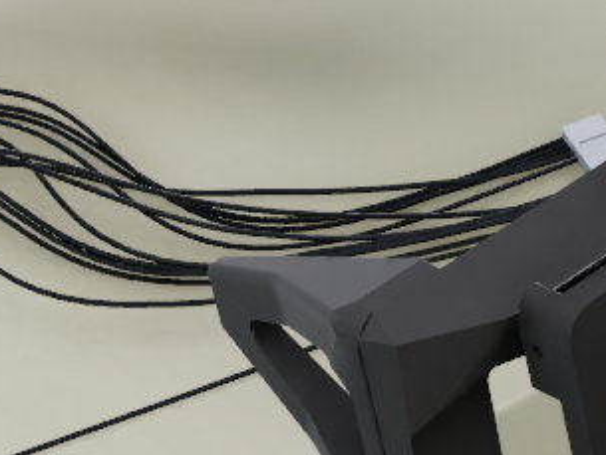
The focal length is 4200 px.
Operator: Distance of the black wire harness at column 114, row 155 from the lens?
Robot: The distance from the camera to the black wire harness at column 114, row 155 is 942 millimetres.
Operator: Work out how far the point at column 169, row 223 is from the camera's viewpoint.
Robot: The range from the camera to the point at column 169, row 223 is 929 millimetres.
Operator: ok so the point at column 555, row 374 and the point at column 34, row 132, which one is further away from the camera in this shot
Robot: Seen from the camera, of the point at column 555, row 374 and the point at column 34, row 132 the further one is the point at column 34, row 132.
